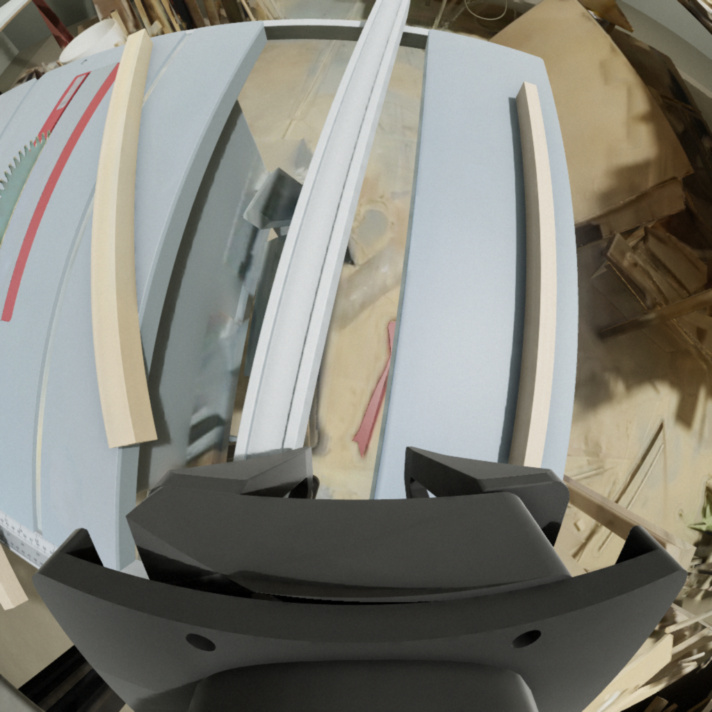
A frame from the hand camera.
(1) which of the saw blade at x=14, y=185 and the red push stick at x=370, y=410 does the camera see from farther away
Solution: the red push stick
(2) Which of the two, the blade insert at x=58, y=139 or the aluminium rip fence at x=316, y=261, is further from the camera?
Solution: the blade insert
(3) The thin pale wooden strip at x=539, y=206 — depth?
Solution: about 213mm
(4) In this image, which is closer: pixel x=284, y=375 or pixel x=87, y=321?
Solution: pixel x=284, y=375
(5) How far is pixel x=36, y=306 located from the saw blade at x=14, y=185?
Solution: about 167mm
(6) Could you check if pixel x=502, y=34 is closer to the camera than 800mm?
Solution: no
